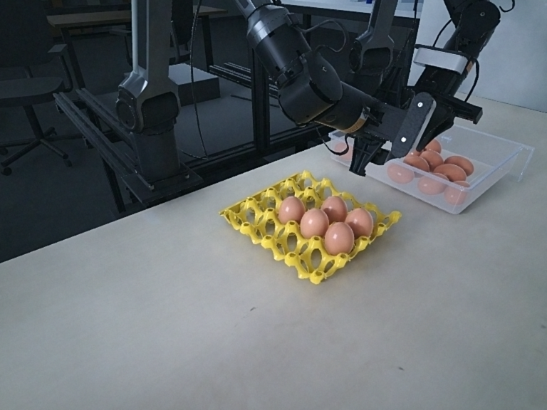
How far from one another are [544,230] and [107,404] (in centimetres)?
68.3

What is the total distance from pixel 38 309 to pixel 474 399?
0.529 metres

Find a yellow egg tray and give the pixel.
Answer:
[315,275]

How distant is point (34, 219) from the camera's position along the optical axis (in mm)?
1901

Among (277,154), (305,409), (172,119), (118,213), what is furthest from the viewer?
(277,154)

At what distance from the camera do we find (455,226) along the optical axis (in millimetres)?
603

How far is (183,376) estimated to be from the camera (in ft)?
1.276

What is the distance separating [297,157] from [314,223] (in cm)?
34.0

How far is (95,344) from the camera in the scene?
423 mm

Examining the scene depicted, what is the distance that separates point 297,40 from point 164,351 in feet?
1.273

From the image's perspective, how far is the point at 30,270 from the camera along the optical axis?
0.525m

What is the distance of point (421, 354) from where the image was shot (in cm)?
40.8

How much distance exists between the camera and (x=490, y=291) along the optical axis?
484mm

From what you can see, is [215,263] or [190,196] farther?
[190,196]

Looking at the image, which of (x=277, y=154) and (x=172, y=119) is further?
(x=277, y=154)

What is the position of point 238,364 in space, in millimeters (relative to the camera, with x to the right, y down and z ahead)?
(-40, 180, 399)

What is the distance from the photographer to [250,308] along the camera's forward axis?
18.28 inches

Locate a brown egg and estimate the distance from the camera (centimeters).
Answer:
[340,243], 48.7 centimeters

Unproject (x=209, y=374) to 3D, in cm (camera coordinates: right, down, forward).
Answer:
(-7.1, 18.7, 39.0)
